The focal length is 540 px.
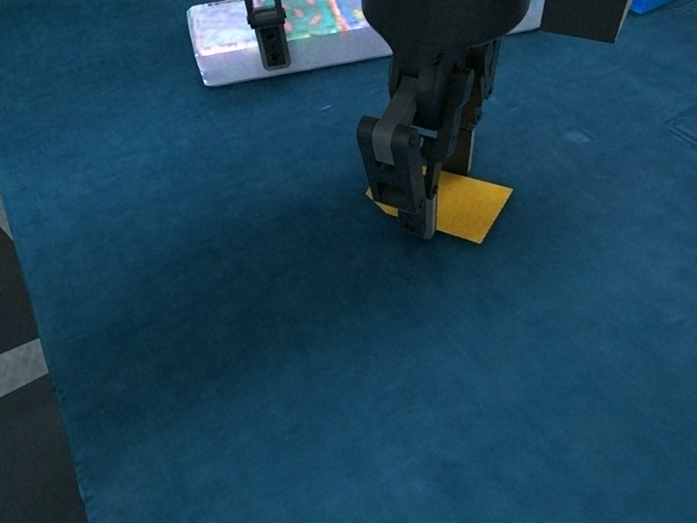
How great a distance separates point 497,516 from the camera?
0.224m

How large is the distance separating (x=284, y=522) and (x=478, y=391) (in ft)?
0.349

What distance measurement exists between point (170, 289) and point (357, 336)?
0.115 meters

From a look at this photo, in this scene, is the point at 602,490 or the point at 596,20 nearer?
the point at 596,20

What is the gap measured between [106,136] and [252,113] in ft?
0.365

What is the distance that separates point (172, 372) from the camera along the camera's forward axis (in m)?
0.282

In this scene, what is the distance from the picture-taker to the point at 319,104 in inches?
16.30

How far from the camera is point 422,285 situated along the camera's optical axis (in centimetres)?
30.1

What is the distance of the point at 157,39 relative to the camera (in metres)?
0.498

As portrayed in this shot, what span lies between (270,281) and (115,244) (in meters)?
0.107

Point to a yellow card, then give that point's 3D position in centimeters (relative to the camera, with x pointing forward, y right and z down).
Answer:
(476, 214), at (32.5, 7.8, -2.8)

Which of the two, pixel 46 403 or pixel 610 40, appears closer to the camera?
pixel 610 40

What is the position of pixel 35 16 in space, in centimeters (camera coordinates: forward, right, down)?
(54.6, -31.1, -24.4)

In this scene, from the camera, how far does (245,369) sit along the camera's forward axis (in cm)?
27.9

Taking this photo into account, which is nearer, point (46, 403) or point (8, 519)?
point (8, 519)

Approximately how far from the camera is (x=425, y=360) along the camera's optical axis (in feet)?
0.891

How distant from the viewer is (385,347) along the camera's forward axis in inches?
10.97

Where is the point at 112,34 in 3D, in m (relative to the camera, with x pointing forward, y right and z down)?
(0.510, -0.220, -0.212)
